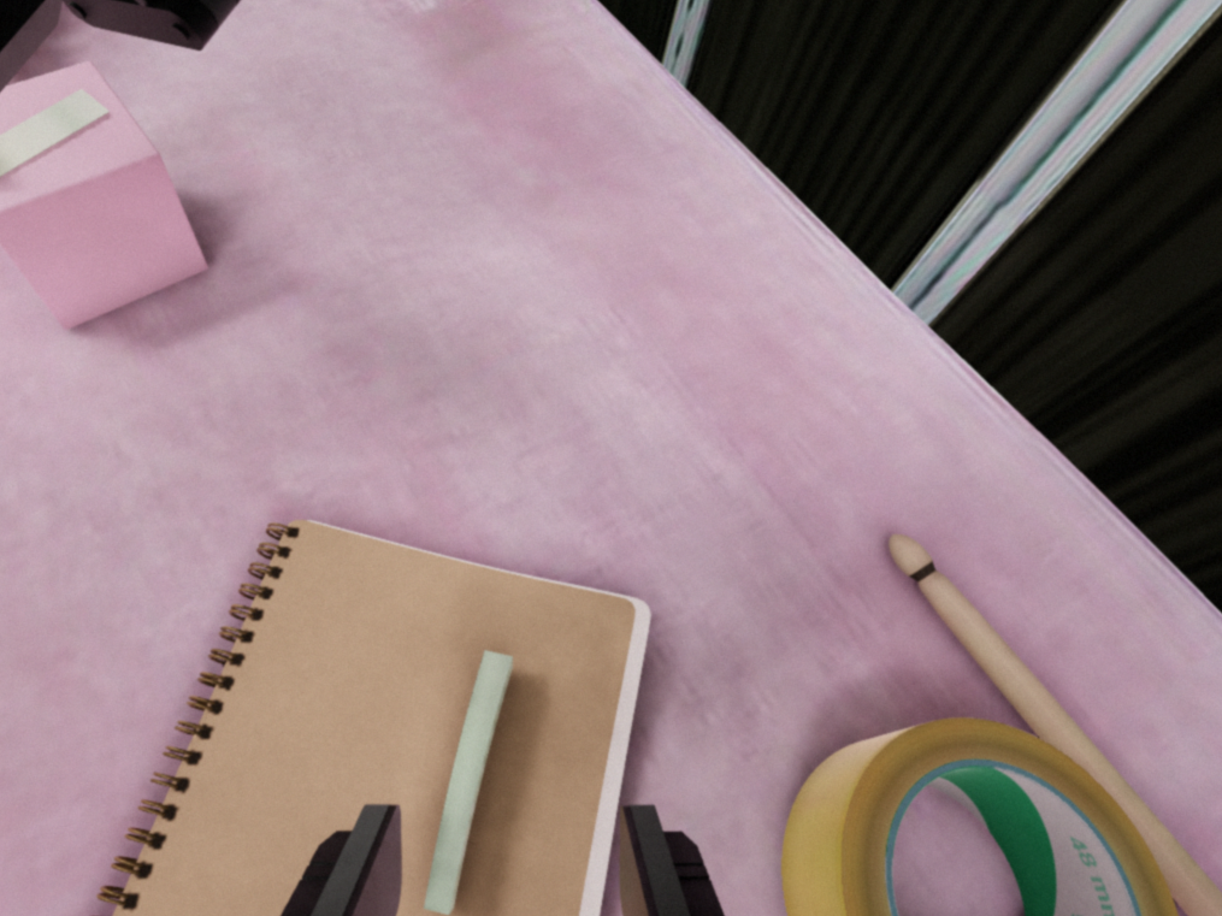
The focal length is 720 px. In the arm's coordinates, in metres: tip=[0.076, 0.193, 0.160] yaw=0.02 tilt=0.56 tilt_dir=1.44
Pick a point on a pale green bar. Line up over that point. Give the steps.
Pale green bar: at (488, 697)
Where the gripper would land: (491, 856)
Offset right in the image ≈ -0.003 m
Offset up in the image ≈ 0.046 m
Image right, in the arm's axes = (cos(yaw), sin(yaw)) = (cos(0.02), sin(0.02)) = (1.000, 0.020)
Image up, in the arm's axes = (-sin(yaw), cos(yaw)) = (-0.020, 1.000)
Move = offset right × image right + offset up × image up = -0.003 × (1.000, 0.020) + 0.046 × (-0.020, 1.000) = (-0.004, 0.046) m
Goal = tip + move = (0.076, 0.193) + (-0.004, 0.046) = (0.072, 0.239) m
Distance to move = √((-0.004)² + 0.046²) = 0.046 m
Lined up already (within 0.02 m)? 0.046 ≥ 0.02, so no
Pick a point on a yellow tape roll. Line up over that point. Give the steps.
Yellow tape roll: at (1025, 802)
Where the gripper would land: (491, 856)
Offset right in the image ≈ 0.175 m
Offset up in the image ≈ 0.016 m
Image right, in the arm's axes = (cos(yaw), sin(yaw)) = (cos(0.02), sin(0.02)) = (1.000, 0.020)
Image up, in the arm's axes = (-sin(yaw), cos(yaw)) = (-0.020, 1.000)
Move = offset right × image right + offset up × image up = 0.175 × (1.000, 0.020) + 0.016 × (-0.020, 1.000) = (0.175, 0.019) m
Goal = tip + move = (0.076, 0.193) + (0.175, 0.019) = (0.251, 0.212) m
Distance to move = √(0.175² + 0.019²) = 0.176 m
Lined up already (within 0.02 m)? 0.176 ≥ 0.02, so no
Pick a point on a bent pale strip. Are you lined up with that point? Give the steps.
Bent pale strip: at (49, 131)
Where the gripper would land: (491, 856)
Offset right in the image ≈ -0.188 m
Offset up in the image ≈ 0.255 m
Image right, in the arm's axes = (cos(yaw), sin(yaw)) = (cos(0.02), sin(0.02)) = (1.000, 0.020)
Image up, in the arm's axes = (-sin(yaw), cos(yaw)) = (-0.020, 1.000)
Move = offset right × image right + offset up × image up = -0.188 × (1.000, 0.020) + 0.255 × (-0.020, 1.000) = (-0.193, 0.251) m
Goal = tip + move = (0.076, 0.193) + (-0.193, 0.251) = (-0.117, 0.444) m
Distance to move = √((-0.193)² + 0.251²) = 0.317 m
Lined up (within 0.02 m)? 0.317 ≥ 0.02, so no
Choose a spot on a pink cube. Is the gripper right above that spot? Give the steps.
Pink cube: at (92, 256)
Where the gripper would land: (491, 856)
Offset right in the image ≈ -0.179 m
Offset up in the image ≈ 0.225 m
Image right, in the arm's axes = (cos(yaw), sin(yaw)) = (cos(0.02), sin(0.02)) = (1.000, 0.020)
Image up, in the arm's axes = (-sin(yaw), cos(yaw)) = (-0.020, 1.000)
Move = offset right × image right + offset up × image up = -0.179 × (1.000, 0.020) + 0.225 × (-0.020, 1.000) = (-0.183, 0.221) m
Goal = tip + move = (0.076, 0.193) + (-0.183, 0.221) = (-0.107, 0.414) m
Distance to move = √((-0.183)² + 0.221²) = 0.287 m
Lined up (within 0.02 m)? 0.287 ≥ 0.02, so no
